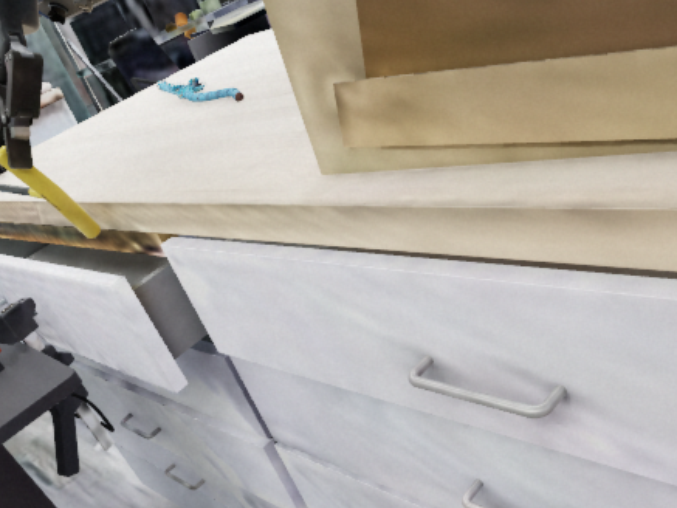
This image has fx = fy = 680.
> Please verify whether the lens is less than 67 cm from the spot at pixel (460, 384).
Yep.
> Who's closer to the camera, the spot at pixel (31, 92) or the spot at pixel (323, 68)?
The spot at pixel (323, 68).
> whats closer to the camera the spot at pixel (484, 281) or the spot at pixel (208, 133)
The spot at pixel (484, 281).
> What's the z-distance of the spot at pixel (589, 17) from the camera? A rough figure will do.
Approximately 38 cm.
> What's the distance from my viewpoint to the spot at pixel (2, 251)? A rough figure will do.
Approximately 130 cm.
